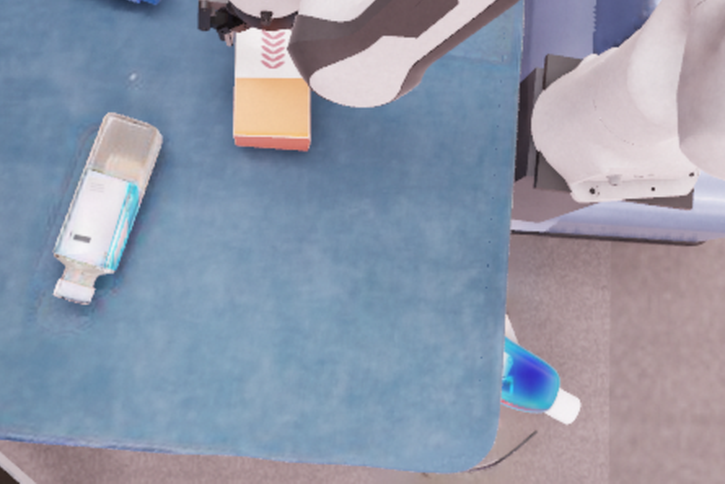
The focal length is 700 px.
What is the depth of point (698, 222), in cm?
127.1
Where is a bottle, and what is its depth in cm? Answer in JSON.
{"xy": [100, 198], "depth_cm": 73.9}
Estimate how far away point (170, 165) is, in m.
0.806
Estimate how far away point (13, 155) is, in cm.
78.6
